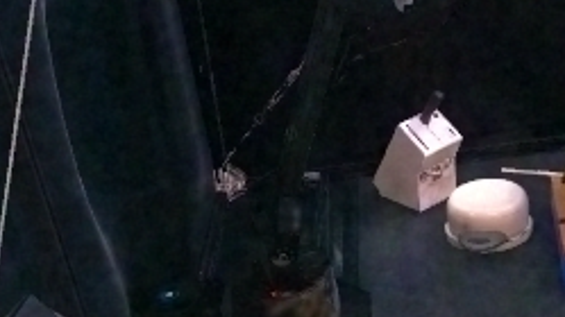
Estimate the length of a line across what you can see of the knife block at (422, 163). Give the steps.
True size ≈ 13.8 cm
Opposite edges: (404, 205), (443, 117)
Size in pixels = sqrt((443 - 404)^2 + (205 - 117)^2) = 96 px
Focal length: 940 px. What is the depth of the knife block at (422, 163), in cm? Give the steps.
Depth = focal length * true size / size in pixels = 940 * 13.8 / 96 = 135.1 cm
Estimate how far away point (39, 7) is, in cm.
82.8
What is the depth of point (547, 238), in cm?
125.5
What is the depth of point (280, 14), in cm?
140.9
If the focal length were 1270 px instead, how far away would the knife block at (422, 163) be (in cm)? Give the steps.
Depth = focal length * true size / size in pixels = 1270 * 13.8 / 96 = 182.6 cm
